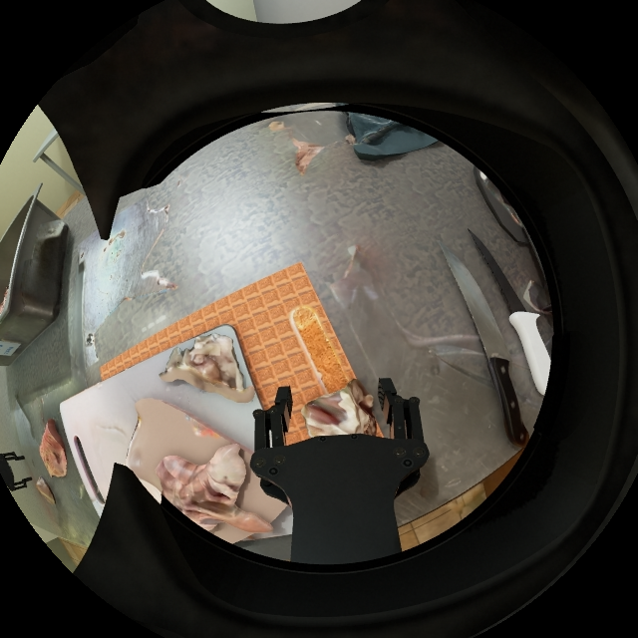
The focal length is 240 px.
Query: Identify whichever of the point at (450,562) and the dark handled steel knife at (473,293) lies farther from the camera.
[A] the dark handled steel knife at (473,293) [B] the point at (450,562)
Result: [A] the dark handled steel knife at (473,293)
Query: From where this photo was taken, how far away is the white handled knife at (518,315)?
[A] 26.6 cm [B] 16.8 cm [C] 42.1 cm
Result: [A] 26.6 cm
Query: Estimate, in the real 3D scene, the distance from the dark handled steel knife at (473,293) to the white handled knife at (518,315).
[A] 5.6 cm [B] 8.2 cm
Result: [B] 8.2 cm
Query: Find the distance between the point at (317,336) and the camera.
[A] 20.0 cm [B] 42.0 cm [C] 60.9 cm [D] 29.0 cm
Result: [D] 29.0 cm
Query: Which one is more distant from the lens: the point at (213,231) or the point at (402,474)?
[A] the point at (402,474) [B] the point at (213,231)
Result: [B] the point at (213,231)
